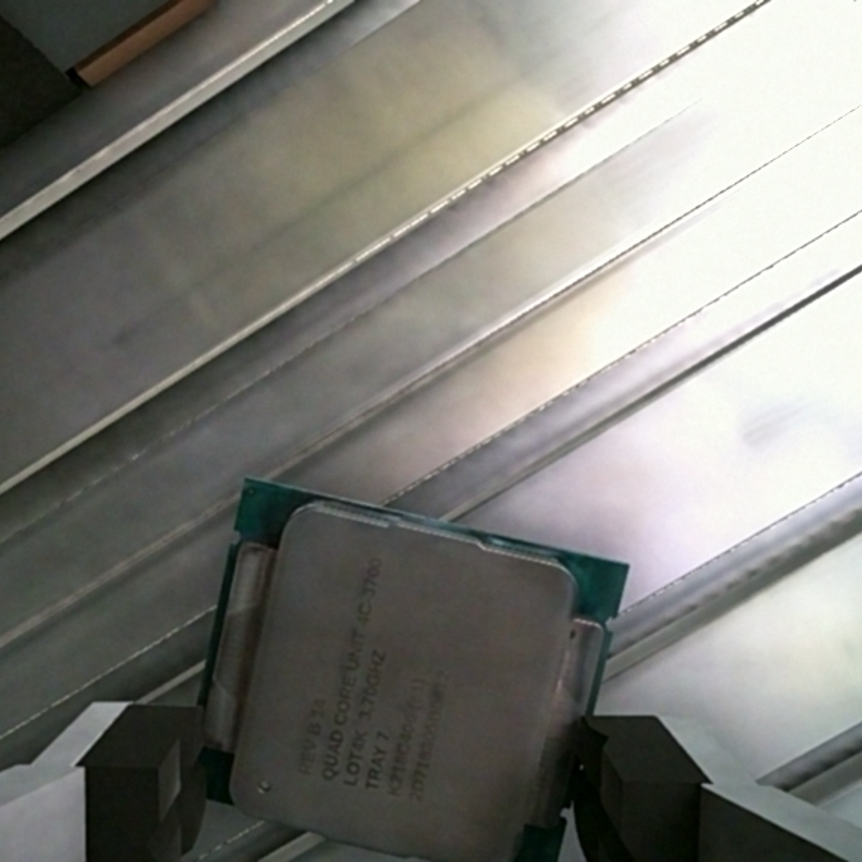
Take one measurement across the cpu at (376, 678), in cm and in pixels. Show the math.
Actual size ≈ 5.0 cm
Opposite edges: (209, 641), (580, 725)
Size in pixels = √((580 − 209)² + (725 − 641)²) = 380 px
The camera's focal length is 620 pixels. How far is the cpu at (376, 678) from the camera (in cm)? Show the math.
Distance from the camera = focal length × actual size / size in pixels = 620 × 5.0 / 380 = 8.2 cm
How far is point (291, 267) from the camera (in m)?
0.11
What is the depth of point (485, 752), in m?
0.08
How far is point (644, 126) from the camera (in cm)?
11.4
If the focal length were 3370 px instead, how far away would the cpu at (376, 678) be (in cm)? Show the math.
Distance from the camera = focal length × actual size / size in pixels = 3370 × 5.0 / 380 = 44.3 cm
